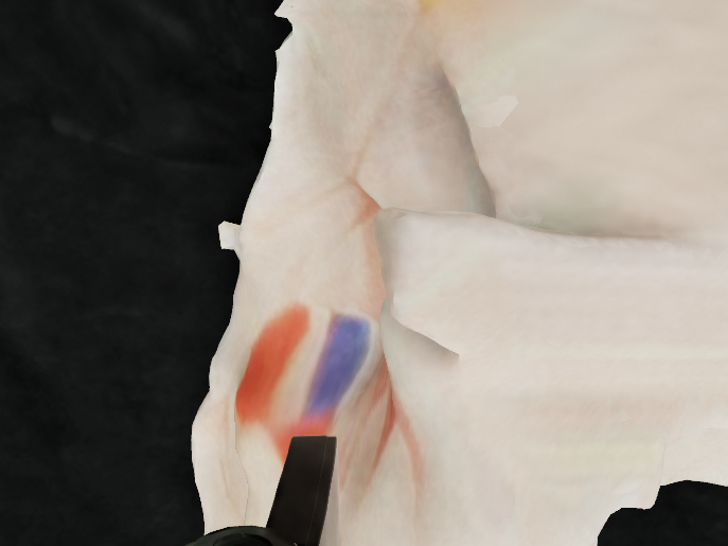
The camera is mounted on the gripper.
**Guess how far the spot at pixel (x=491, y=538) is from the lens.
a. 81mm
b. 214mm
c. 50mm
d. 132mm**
b

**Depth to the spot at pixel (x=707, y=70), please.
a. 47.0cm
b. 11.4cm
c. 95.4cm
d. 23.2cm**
d

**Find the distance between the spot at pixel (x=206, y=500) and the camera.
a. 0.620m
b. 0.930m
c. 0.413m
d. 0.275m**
d

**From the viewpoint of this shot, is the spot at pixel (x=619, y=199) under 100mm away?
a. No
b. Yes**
a

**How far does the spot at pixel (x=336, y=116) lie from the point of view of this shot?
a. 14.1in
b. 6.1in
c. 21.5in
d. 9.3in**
d

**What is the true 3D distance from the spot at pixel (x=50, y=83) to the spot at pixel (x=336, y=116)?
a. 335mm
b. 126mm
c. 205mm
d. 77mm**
d

